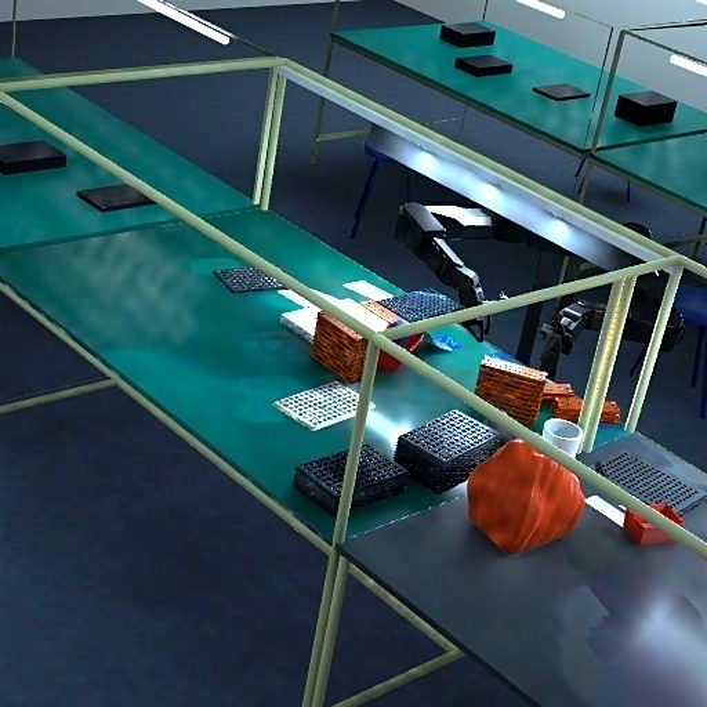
The red bag at (x=522, y=511) and the spot at pixel (x=554, y=642) sit about 0.36 m from each other.
The camera is separated from the spot at pixel (x=228, y=536) by 4.97 m.
From where the picture was taken, the spot at pixel (x=500, y=569) is about 3.72 m away.
Looking through the camera, the red bag at (x=522, y=511) is about 3.70 m away.
From the viewpoint of this photo, the white perforated tray at (x=319, y=406) is 4.29 m away.
The spot at pixel (x=489, y=561) is at a depth of 3.74 m.
